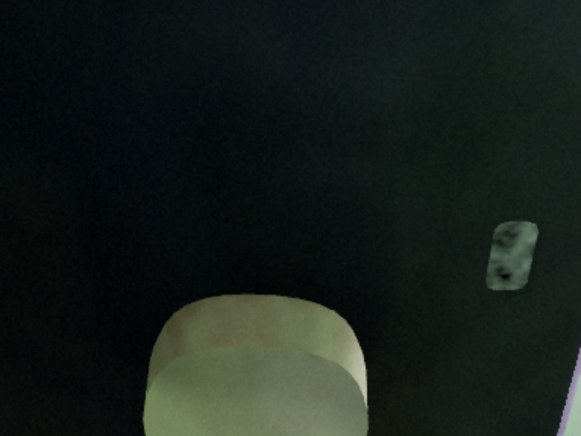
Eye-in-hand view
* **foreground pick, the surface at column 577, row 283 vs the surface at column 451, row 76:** The surface at column 451, row 76
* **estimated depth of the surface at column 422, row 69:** 4.7 inches
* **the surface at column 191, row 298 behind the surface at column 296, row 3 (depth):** 1.2 inches
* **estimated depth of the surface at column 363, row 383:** 4.6 inches
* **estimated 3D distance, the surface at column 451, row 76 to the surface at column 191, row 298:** 1.8 inches
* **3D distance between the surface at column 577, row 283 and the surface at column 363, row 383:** 1.5 inches
